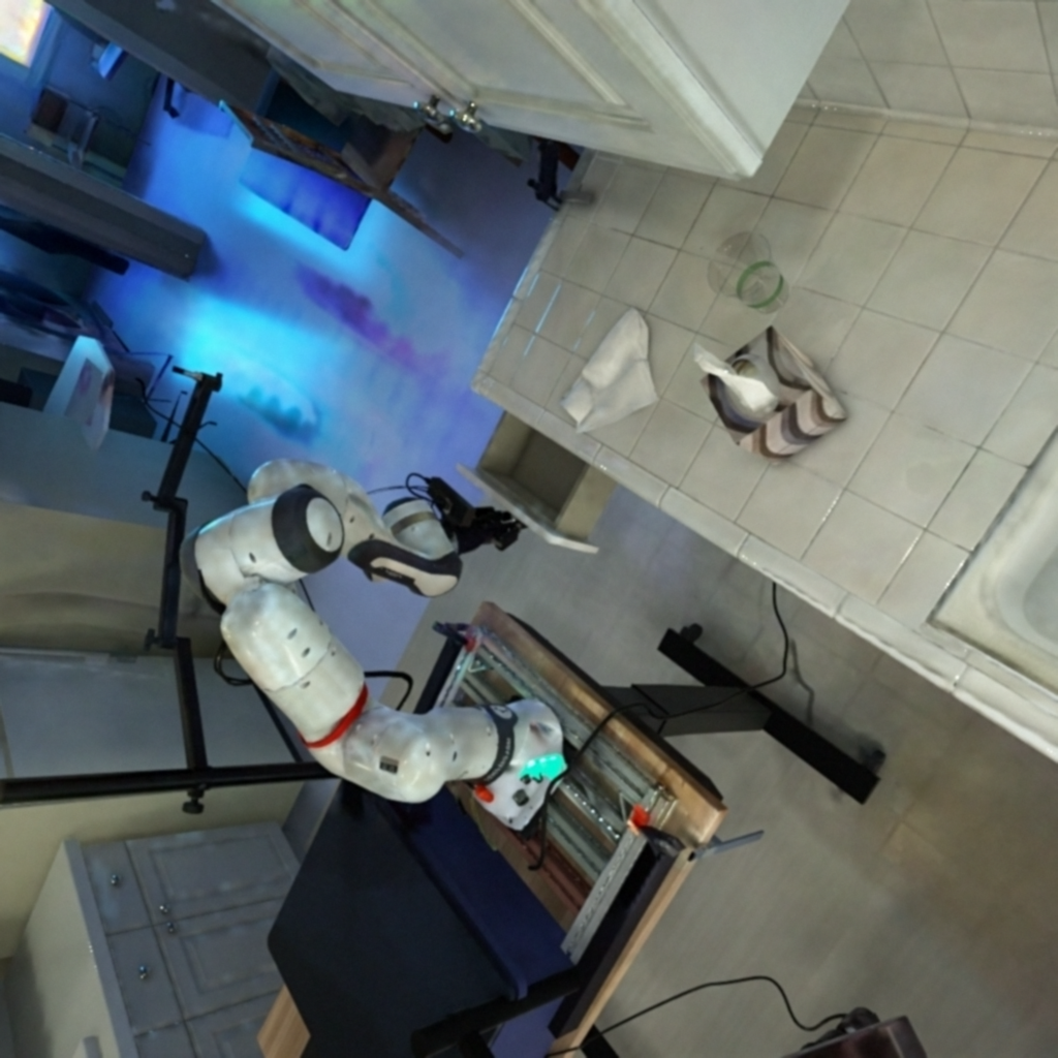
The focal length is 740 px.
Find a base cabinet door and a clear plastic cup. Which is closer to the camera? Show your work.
Base cabinet door: pixel (174, 905), depth ≈ 247.9 cm
Clear plastic cup: pixel (763, 279), depth ≈ 98.9 cm
Comparison: 98.9 < 247.9
Closer: clear plastic cup
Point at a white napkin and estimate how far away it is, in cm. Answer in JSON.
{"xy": [631, 386], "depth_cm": 122.0}
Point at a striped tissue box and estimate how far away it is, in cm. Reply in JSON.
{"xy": [774, 442], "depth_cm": 97.2}
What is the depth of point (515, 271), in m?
2.842
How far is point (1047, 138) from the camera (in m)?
0.882
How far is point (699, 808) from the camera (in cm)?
111.1
